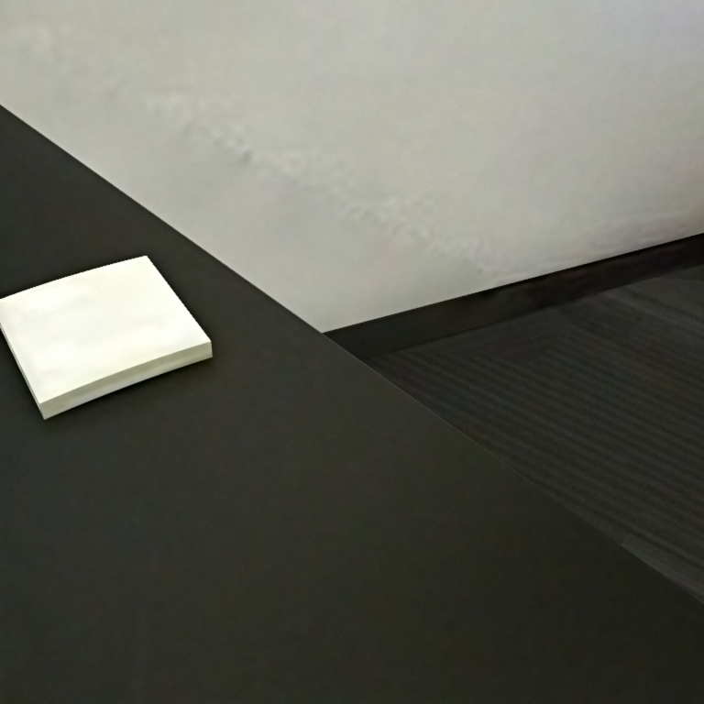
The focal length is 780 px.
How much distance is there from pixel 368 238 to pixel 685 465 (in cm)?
69.4

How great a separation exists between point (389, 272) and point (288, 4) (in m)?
0.532

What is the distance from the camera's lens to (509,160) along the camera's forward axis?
1.387 metres

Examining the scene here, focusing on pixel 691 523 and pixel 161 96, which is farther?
pixel 691 523

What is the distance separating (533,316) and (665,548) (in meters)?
0.586

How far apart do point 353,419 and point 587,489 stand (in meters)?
1.114

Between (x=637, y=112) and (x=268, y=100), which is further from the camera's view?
(x=637, y=112)

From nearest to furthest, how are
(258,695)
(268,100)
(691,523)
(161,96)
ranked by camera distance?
(258,695)
(161,96)
(268,100)
(691,523)

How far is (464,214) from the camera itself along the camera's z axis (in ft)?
4.678

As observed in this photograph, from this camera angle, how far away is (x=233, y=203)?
1.208m

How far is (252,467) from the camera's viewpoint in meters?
0.314

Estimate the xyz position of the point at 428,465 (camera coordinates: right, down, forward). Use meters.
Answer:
(0.031, 0.046, 0.319)

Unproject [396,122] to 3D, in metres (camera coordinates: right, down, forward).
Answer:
(0.070, -0.362, 1.236)

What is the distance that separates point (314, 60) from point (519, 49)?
1.148 ft

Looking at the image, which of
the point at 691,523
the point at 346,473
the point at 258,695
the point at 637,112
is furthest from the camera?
the point at 637,112

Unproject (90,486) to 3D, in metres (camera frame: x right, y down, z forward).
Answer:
(-0.101, 0.052, 0.304)

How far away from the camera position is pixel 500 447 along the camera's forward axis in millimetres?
1414

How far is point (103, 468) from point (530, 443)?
3.927 feet

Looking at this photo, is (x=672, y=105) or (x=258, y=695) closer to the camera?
(x=258, y=695)

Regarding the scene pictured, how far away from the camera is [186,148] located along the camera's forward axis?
1.118 metres

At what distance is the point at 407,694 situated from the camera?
0.249m

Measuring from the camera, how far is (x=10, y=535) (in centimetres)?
28.6

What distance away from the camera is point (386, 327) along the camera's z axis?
5.023 feet
